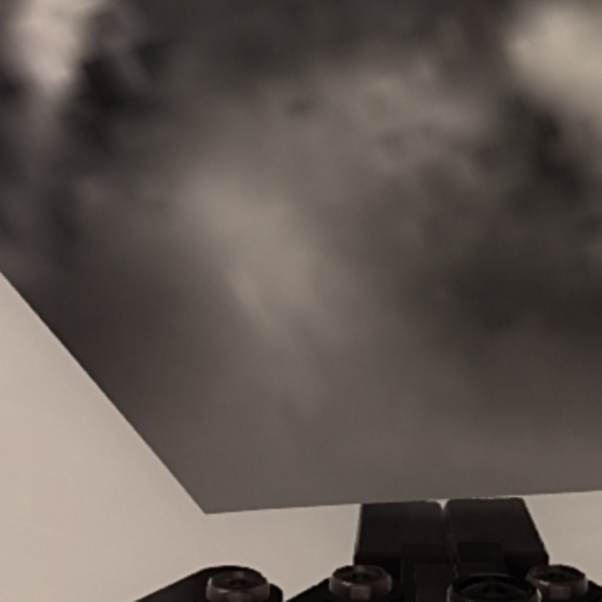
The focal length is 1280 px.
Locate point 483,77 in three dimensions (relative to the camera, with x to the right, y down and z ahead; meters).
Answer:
(0.016, -0.019, 0.110)

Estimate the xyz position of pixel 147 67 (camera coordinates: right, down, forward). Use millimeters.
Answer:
(-13, -20, 109)

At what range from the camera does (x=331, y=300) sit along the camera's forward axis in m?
0.12

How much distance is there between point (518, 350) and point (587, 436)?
12mm

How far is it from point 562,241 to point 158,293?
0.04m

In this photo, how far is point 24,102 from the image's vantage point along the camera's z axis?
0.360ft

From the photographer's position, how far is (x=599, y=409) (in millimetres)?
122

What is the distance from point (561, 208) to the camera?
4.52 inches

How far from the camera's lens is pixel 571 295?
0.386 ft

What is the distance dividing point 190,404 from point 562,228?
3.8cm

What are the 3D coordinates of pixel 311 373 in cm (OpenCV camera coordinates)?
(0.1, 0.7, 12.0)

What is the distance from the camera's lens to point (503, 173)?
11.3 centimetres

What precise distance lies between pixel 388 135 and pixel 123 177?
23mm

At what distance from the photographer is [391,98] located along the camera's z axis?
0.11 meters

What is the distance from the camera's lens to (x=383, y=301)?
11.8cm

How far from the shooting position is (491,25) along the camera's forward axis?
0.11 meters

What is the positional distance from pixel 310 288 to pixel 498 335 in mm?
18
